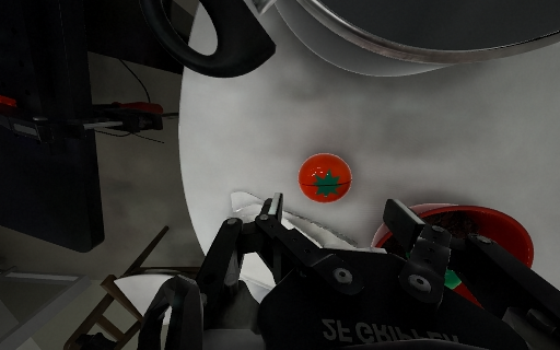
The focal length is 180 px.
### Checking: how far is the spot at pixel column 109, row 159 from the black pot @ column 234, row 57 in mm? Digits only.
1448

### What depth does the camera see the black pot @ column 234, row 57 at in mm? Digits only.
106

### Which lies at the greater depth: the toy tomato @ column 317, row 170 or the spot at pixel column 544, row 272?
spot at pixel column 544, row 272

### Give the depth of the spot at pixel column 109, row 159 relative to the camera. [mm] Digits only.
1129

